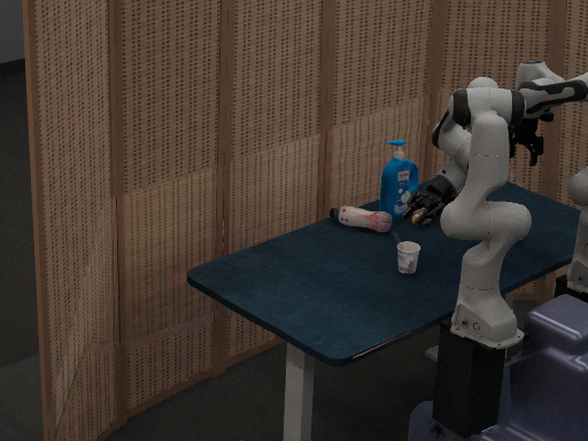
The depth of the white paper cup at (408,261) is 4.3 m.
Measured in 3D, the distance from the white paper cup at (408,261) to the surface at (100,195) is 1.0 m.
From where the picture was taken, the surface at (100,195) is about 4.3 m away.
The surface at (126,184) has a depth from the camera of 4.4 m.
The image puts the surface at (267,36) at a depth of 4.7 m.
Out of the surface at (396,186) and the surface at (37,273), the one further from the camera is the surface at (396,186).
From where the picture was taken, the surface at (466,137) is about 4.3 m away.
The estimated depth of the surface at (459,12) from the camera is 5.2 m.
